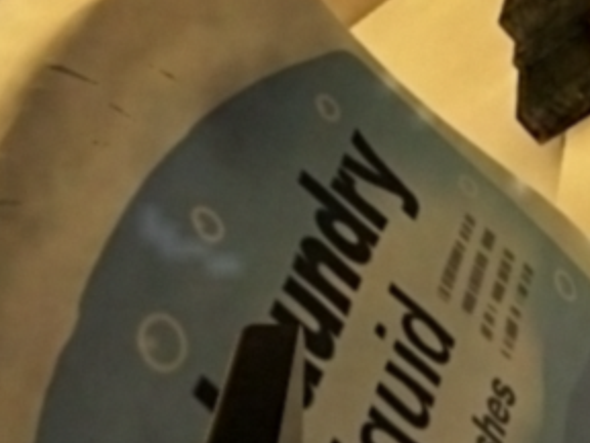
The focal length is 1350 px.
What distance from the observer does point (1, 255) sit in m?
0.222

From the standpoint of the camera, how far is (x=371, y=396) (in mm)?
265

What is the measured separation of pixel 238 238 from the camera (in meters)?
0.259

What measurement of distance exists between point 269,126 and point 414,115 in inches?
1.89

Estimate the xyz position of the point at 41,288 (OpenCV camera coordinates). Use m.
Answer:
(-0.041, 0.011, 0.225)

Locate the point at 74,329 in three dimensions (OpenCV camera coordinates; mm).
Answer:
(-36, 17, 227)

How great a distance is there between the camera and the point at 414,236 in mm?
295

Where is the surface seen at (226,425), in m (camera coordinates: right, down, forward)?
(-0.006, 0.019, 0.130)

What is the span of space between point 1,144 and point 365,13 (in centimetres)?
77.8

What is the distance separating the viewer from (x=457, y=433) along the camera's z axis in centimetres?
27.7

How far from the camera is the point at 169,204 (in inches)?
9.86

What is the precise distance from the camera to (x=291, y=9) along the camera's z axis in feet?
0.980

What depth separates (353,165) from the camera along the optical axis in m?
0.292

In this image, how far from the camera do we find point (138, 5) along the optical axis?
0.877 feet

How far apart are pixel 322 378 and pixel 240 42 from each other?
0.243 feet

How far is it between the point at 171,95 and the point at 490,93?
1.266 ft
